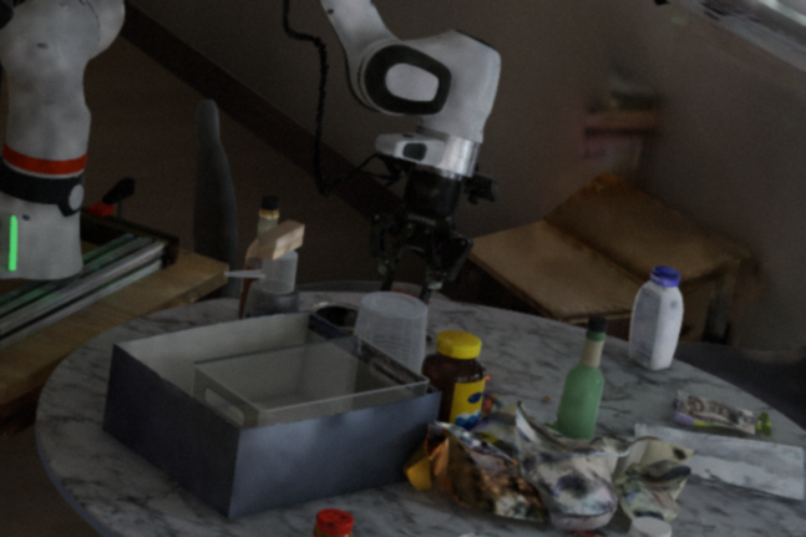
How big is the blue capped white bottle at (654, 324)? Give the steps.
Real span ≈ 11.6 cm
Endpoints: (646, 367), (663, 286)
Apparent span = sqrt((663 - 646)^2 + (367 - 286)^2) = 83 px
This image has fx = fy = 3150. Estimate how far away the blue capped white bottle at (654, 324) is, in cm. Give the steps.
Distance from the camera = focal length * real span / apparent span = 3150 * 11.6 / 83 = 440.2 cm
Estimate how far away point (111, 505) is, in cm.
367.7
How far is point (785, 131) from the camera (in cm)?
559.4
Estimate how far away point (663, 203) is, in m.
5.93
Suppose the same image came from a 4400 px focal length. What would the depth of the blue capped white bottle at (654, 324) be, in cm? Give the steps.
Distance from the camera = focal length * real span / apparent span = 4400 * 11.6 / 83 = 614.9 cm
